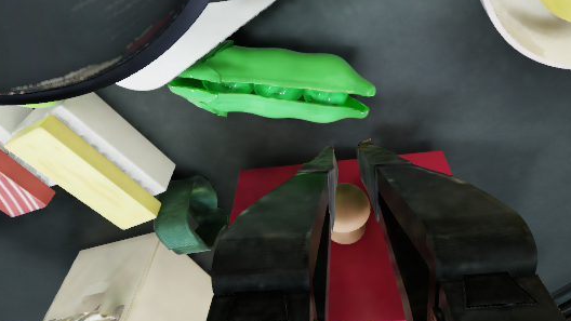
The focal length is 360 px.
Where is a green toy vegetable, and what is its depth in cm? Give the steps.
Position in the image: (261, 102)
Opposite edges: (175, 93), (367, 115)
Apparent size = √((367 - 175)² + (115 - 93)²) = 193 px
Real size ≈ 8.5 cm
Depth = focal length × real size / apparent size = 360 × 8.5 / 193 = 15.9 cm
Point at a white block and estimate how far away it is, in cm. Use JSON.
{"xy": [104, 129], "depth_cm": 18.5}
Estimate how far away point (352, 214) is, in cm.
15.3
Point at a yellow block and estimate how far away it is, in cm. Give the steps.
Position in the image: (121, 200)
Opposite edges: (24, 127), (152, 219)
Apparent size = √((152 - 24)² + (219 - 127)²) = 158 px
Real size ≈ 7.7 cm
Depth = focal length × real size / apparent size = 360 × 7.7 / 158 = 17.5 cm
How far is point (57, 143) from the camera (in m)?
0.167
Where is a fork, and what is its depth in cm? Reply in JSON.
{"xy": [68, 320], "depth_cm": 18.1}
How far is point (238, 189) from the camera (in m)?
0.199
